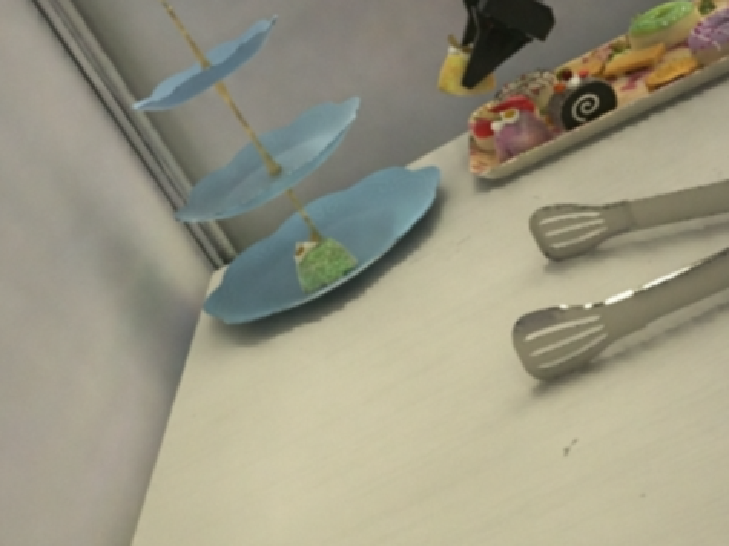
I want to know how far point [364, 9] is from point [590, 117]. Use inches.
Just about 13.8 in.
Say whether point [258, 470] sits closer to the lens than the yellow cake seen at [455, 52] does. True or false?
True.
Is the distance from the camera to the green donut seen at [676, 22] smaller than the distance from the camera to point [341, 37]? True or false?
True.
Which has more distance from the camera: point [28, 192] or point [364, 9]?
I'd go with point [364, 9].
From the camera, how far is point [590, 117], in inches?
31.3 in from the camera.
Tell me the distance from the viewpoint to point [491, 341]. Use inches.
The depth is 22.6 in.
